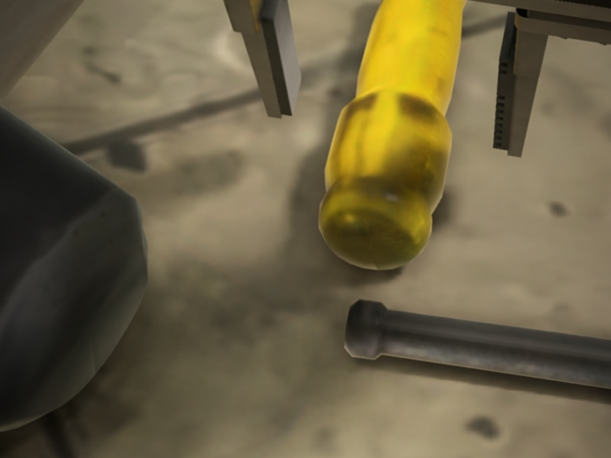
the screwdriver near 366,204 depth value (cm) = 43
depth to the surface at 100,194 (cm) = 39
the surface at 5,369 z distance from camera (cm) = 38
